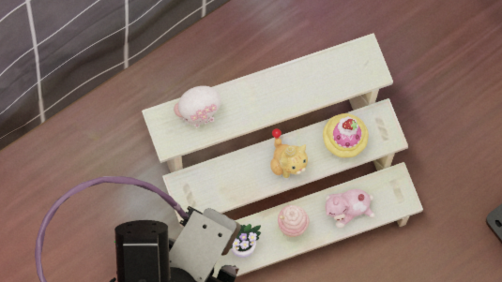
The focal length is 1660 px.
> i wonder if the yellow toy at (343,137) is wider than 0.02 meters
Format: JSON
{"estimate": true}
> From where this photo was taken, how far away is the tall pink toy at (295,218)? [metres] Format: JSON
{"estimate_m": 1.98}
> I'm about to grab the tall pink toy at (295,218). How wide is it? [metres] Format: JSON
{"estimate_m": 0.04}
